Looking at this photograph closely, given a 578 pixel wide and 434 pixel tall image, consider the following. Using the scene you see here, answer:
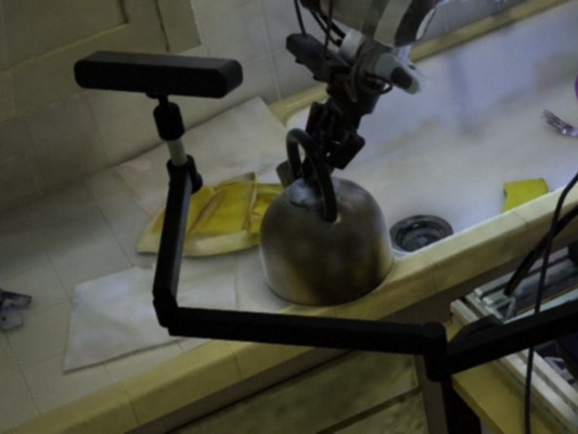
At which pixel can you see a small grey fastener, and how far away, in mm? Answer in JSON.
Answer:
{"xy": [11, 322], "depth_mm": 2135}

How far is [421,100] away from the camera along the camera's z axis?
8.418 ft

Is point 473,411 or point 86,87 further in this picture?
point 473,411

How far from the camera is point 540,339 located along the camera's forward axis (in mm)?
1287

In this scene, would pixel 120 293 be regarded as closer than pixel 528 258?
No

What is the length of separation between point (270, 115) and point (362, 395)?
559 mm

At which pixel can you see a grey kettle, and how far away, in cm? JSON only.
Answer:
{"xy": [297, 268], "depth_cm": 199.9}

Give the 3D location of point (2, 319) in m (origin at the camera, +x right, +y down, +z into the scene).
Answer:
(-0.425, 0.152, 2.115)

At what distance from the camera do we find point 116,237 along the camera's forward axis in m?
2.27

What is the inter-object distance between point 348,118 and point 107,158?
60.1 centimetres

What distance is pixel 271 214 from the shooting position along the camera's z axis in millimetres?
2035

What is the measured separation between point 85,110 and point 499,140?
0.76 m

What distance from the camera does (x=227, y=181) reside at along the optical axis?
88.69 inches

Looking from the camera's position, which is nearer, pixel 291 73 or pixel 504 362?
pixel 504 362

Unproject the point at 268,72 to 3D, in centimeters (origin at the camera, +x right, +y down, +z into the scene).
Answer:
(-3.5, -24.9, 245.7)

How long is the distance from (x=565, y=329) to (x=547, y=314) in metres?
0.02

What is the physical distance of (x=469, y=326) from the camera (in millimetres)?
1862

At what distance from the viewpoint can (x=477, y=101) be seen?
8.544 feet

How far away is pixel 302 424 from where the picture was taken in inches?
83.07
